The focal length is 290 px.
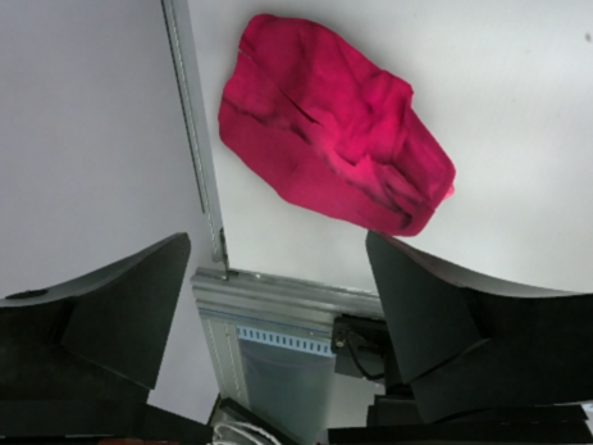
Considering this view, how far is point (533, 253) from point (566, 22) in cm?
20.3

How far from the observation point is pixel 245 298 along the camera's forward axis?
43.9cm

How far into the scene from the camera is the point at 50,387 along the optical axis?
0.225 ft

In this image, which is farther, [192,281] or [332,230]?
[192,281]

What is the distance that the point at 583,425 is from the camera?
0.073 m

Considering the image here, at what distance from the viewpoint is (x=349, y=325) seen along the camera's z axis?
1.305ft

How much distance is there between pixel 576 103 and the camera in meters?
0.228

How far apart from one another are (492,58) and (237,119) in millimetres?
211

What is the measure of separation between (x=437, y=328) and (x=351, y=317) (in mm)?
339

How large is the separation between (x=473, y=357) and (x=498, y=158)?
9.44 inches

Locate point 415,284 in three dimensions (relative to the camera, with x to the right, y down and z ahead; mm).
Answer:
(40, 21, 104)

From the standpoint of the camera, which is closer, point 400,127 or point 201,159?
point 400,127

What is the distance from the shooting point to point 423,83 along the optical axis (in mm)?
238

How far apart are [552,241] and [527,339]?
0.308 metres

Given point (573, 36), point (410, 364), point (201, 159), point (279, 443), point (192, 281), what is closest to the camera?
point (410, 364)

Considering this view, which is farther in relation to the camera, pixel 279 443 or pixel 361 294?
pixel 279 443

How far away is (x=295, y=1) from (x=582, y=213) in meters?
0.308

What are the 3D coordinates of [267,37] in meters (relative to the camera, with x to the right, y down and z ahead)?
(-0.023, -0.141, 0.217)

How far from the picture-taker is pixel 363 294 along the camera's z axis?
40.8cm

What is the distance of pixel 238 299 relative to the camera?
44.3 cm

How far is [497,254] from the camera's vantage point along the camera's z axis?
0.316 metres

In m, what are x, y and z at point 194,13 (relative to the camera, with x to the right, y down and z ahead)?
(-0.087, -0.176, 0.237)

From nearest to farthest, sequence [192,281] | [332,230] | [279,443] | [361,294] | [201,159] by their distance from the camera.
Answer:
[332,230], [201,159], [361,294], [192,281], [279,443]
